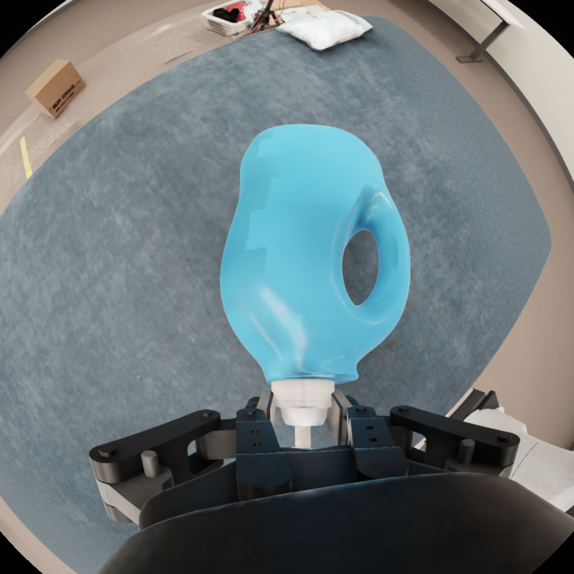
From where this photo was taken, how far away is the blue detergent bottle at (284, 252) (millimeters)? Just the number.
148
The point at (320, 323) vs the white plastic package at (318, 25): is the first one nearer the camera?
yes
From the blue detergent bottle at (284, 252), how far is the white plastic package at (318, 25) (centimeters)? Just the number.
48.2
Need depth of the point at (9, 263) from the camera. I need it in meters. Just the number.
0.249
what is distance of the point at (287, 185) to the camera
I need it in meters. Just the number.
0.176
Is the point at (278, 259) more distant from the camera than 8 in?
no
